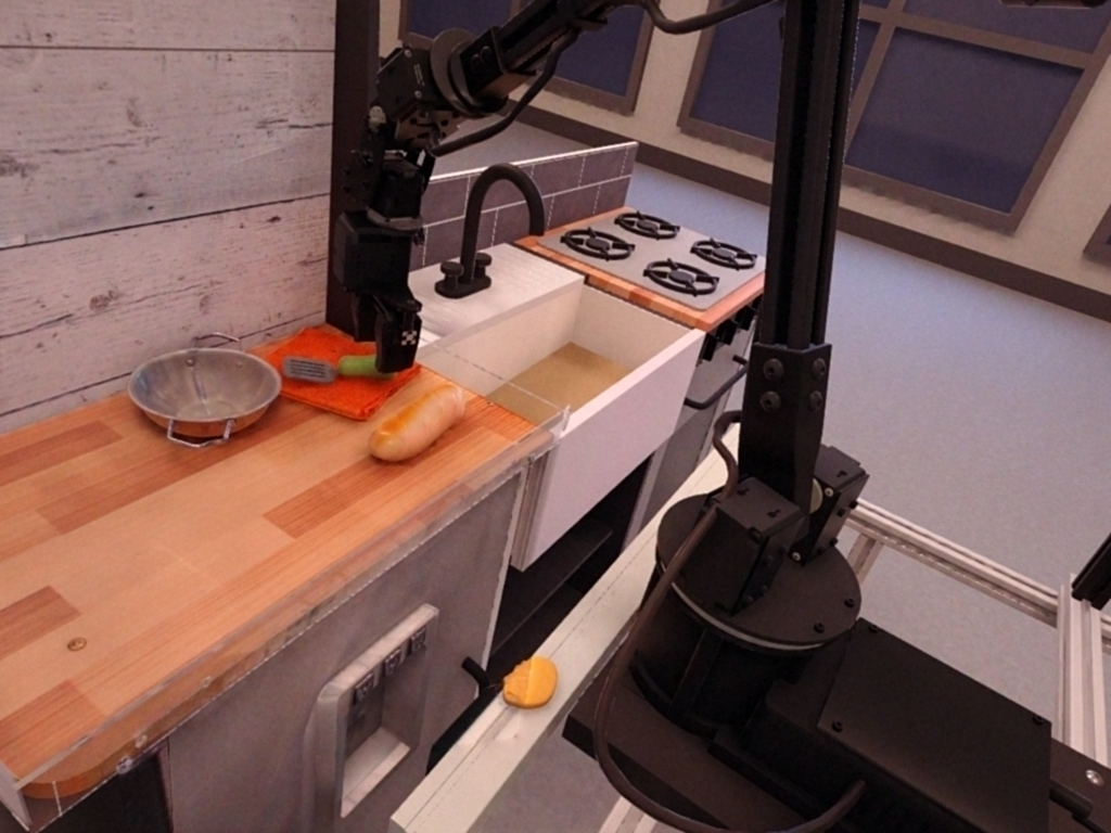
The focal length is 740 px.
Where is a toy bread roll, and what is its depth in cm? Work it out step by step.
Pixel: (444, 404)
Opposite edges: (405, 406), (430, 443)
Apparent size = √((430 - 405)² + (443 - 406)²) = 45 px
Physical size ≈ 3.3 cm
Depth = focal length · physical size / apparent size = 740 · 3.3 / 45 = 54.3 cm
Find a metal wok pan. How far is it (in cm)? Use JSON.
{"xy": [218, 405], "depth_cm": 54.2}
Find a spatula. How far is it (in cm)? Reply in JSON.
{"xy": [306, 367], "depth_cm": 59.1}
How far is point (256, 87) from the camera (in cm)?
52.0
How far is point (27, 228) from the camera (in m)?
0.43
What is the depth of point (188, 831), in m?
0.43
